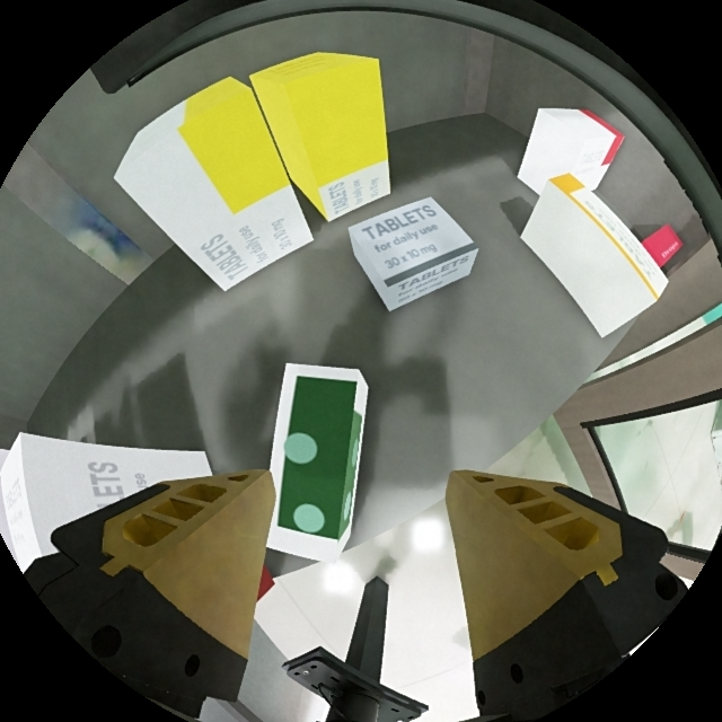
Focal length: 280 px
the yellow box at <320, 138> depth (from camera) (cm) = 13.7
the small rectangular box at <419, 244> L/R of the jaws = right
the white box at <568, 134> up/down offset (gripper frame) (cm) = up 20.2
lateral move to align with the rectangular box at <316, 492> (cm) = left 1.9
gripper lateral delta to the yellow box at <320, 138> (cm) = left 2.5
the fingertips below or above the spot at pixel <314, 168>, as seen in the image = below
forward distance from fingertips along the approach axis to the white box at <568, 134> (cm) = 10.6
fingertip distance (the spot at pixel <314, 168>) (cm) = 19.2
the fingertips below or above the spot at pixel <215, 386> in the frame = below
